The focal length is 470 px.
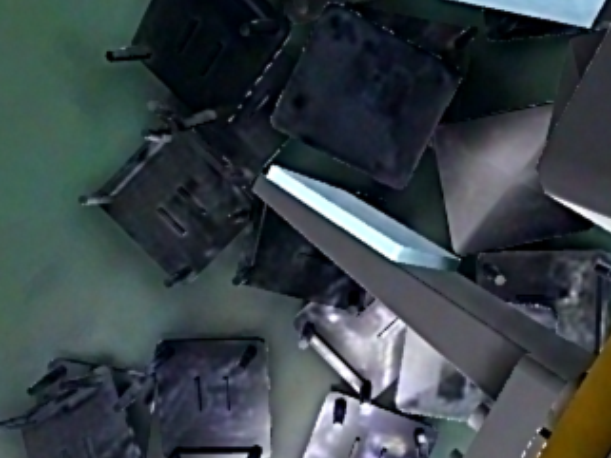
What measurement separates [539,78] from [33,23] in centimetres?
17.0

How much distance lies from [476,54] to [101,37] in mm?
125

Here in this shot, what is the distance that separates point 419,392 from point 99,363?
114mm

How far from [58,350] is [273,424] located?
8.2 cm

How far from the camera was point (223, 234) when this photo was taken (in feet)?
0.539

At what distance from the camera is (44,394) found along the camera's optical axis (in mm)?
183

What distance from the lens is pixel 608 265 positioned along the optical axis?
0.469 feet

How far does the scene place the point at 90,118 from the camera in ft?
0.554

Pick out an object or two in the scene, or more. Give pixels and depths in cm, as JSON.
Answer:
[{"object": "dark square slab", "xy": [354, 94], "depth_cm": 13.2}]

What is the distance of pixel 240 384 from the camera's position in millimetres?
171

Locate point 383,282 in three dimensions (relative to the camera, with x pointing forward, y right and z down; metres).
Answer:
(0.081, 0.015, 0.009)

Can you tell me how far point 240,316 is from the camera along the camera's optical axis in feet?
0.561

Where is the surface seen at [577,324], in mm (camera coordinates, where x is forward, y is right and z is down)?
(150, 93, 32)

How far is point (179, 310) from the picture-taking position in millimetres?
174

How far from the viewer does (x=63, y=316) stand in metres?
0.181
